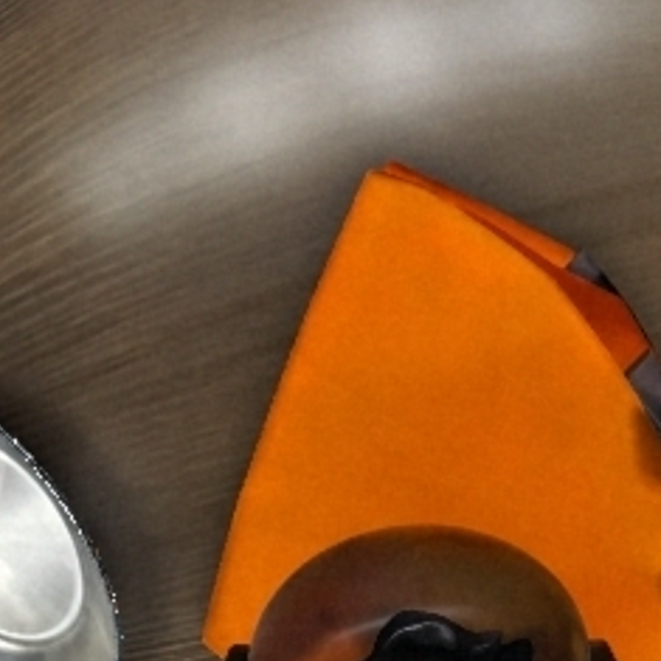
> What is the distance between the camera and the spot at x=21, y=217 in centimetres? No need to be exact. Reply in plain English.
About 16 cm.
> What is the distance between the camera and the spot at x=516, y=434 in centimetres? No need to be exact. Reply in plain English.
About 13 cm.
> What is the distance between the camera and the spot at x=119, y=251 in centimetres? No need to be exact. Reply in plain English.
About 15 cm.
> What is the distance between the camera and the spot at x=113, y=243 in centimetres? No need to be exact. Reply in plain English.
About 15 cm.
